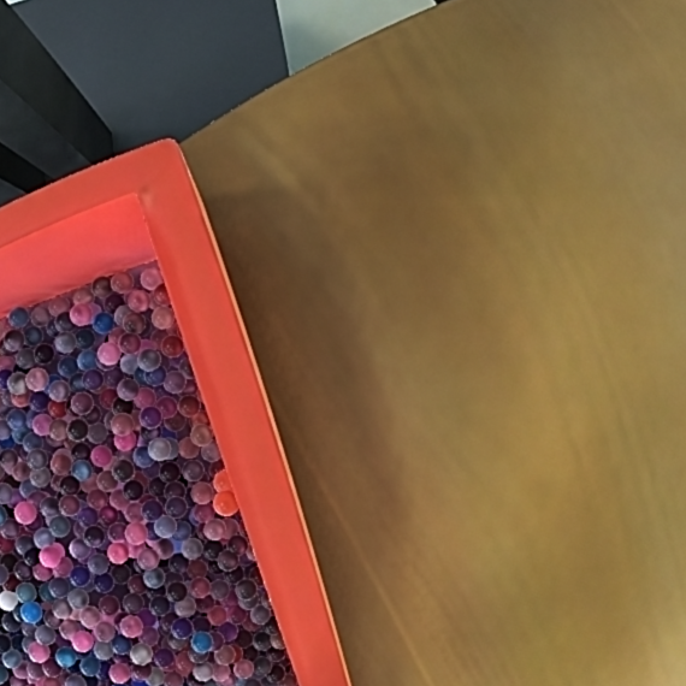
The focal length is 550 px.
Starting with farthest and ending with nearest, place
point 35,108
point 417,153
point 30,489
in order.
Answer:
point 35,108
point 417,153
point 30,489

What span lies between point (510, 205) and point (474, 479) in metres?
0.10

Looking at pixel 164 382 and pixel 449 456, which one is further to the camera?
pixel 449 456

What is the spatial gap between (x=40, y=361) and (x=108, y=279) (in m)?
0.04

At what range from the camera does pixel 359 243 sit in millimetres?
190

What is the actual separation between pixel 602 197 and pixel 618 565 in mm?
153

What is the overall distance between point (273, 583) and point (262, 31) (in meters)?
0.71

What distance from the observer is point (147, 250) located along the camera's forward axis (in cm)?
16.5

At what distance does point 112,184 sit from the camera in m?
0.12

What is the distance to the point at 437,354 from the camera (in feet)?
0.64

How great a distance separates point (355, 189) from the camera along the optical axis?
0.19 m

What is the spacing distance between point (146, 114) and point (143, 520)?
0.61 meters

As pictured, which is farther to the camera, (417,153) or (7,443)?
(417,153)

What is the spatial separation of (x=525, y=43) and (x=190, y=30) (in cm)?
59.1

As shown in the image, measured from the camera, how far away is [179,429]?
0.560ft

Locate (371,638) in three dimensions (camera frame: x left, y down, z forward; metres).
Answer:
(-0.015, 0.114, 0.194)

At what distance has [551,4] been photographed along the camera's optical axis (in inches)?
7.94

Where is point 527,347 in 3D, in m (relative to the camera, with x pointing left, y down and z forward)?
(-0.070, -0.001, 0.200)

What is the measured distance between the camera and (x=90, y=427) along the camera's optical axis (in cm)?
16.4

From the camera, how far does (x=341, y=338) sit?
0.19 meters

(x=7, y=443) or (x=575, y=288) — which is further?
(x=575, y=288)

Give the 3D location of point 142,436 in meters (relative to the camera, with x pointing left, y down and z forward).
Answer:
(0.064, 0.029, 0.164)

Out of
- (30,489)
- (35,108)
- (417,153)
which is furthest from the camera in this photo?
(35,108)
